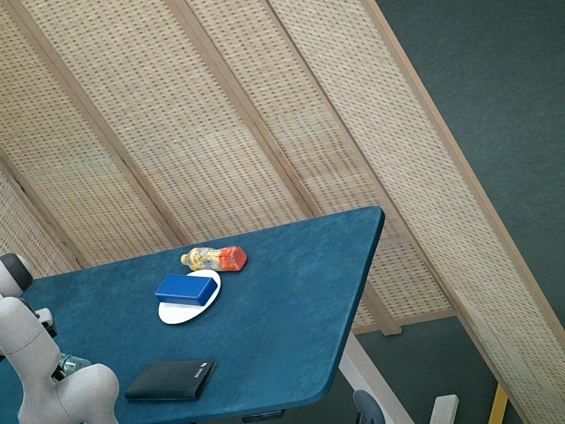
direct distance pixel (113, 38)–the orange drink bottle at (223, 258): 0.7 metres
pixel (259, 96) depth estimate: 4.4 metres
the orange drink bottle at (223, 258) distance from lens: 4.2 metres
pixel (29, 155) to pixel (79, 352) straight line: 0.8 metres
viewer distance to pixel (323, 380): 3.7 metres
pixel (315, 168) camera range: 4.5 metres
